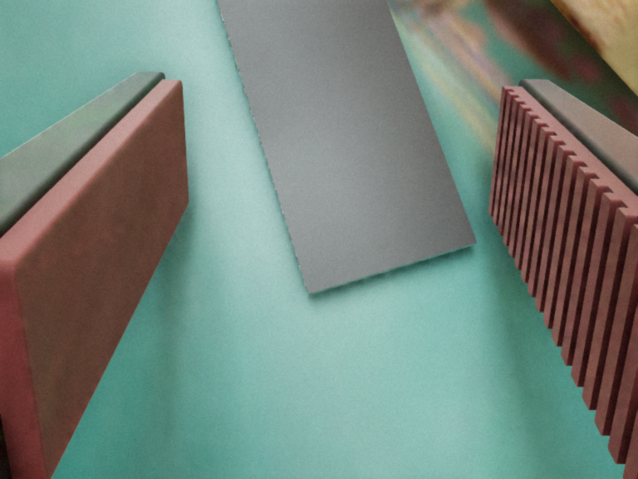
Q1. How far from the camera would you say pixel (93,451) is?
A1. approximately 12.8 cm

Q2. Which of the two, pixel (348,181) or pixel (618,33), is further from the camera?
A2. pixel (348,181)

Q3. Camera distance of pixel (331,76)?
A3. approximately 14.2 cm

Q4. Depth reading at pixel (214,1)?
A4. approximately 15.0 cm

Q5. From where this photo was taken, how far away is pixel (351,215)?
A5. approximately 13.5 cm

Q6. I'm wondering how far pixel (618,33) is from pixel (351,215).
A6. approximately 5.2 cm

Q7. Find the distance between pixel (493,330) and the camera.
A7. approximately 13.3 cm

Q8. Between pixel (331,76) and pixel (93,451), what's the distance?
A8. approximately 7.9 cm

